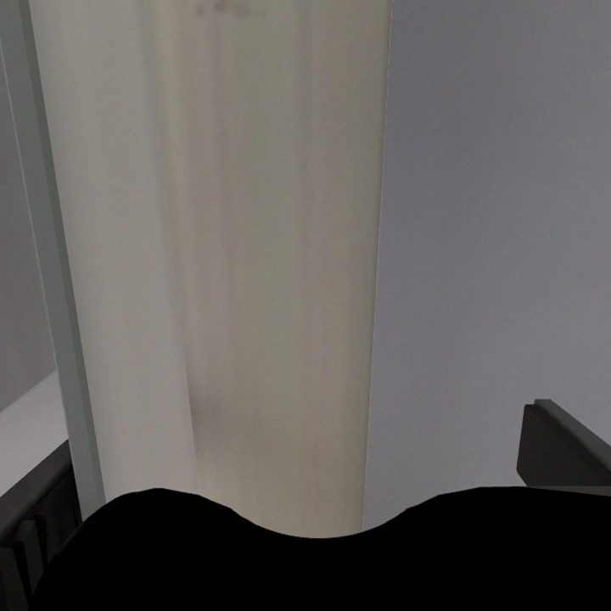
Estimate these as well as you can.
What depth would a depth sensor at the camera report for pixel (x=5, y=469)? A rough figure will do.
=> I'd say 36 cm.
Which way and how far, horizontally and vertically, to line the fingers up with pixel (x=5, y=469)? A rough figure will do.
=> Go 27 cm to the left and 16 cm down.
